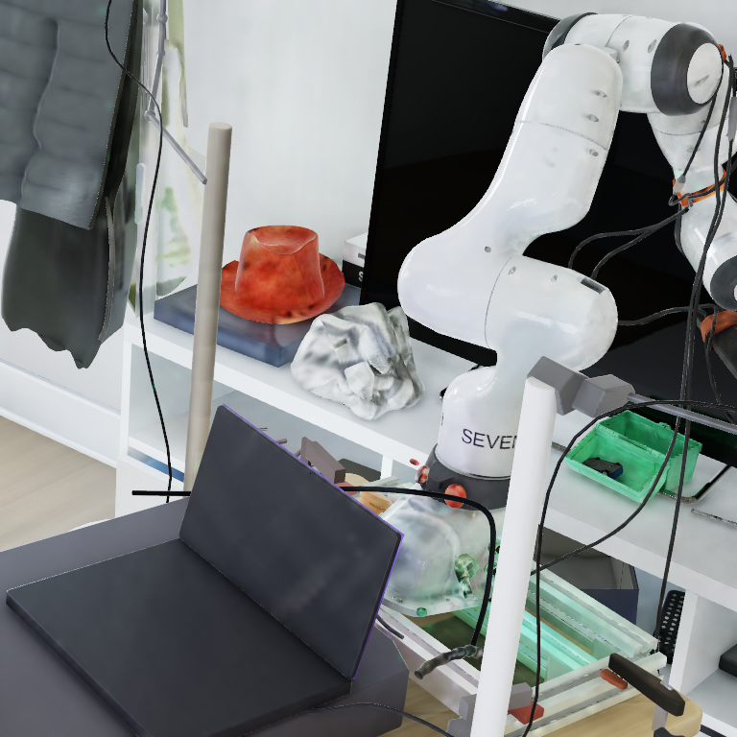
Q: Is the laptop at pixel <218, 667> nearer to the camera than the crumpled cloth at pixel <383, 376>, or the other way round?
(a) the crumpled cloth
(b) the laptop
A: b
Q: If I'm looking through this camera, how far away is the red hat at pixel <274, 292>?
(a) 3.21m
(b) 6.95m
A: a
Q: Work out how far the surface at <632, 516> is from the camera's viewpoint.
(a) 2.14m
(b) 3.60m
A: a
